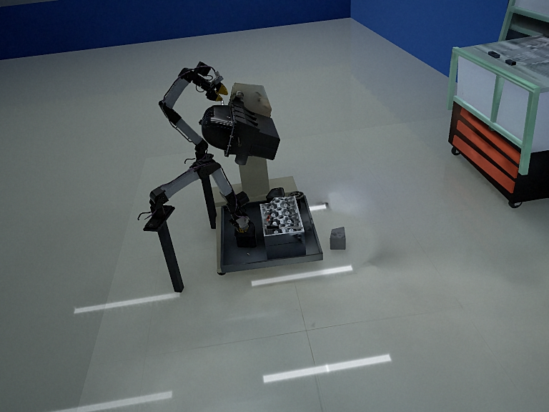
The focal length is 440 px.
The black oil pan @ (216, 136) is at a depth of 222cm.
Of the surface at (256, 146) and the surface at (242, 246), the one with the larger depth is the surface at (242, 246).
The vector from the black oil pan @ (216, 136) to the surface at (300, 257) has a length of 82cm.
The Euclidean distance from the surface at (204, 143) to the surface at (291, 258) measures 88cm.
The distance between the camera and the surface at (204, 143) comes out to 270cm.
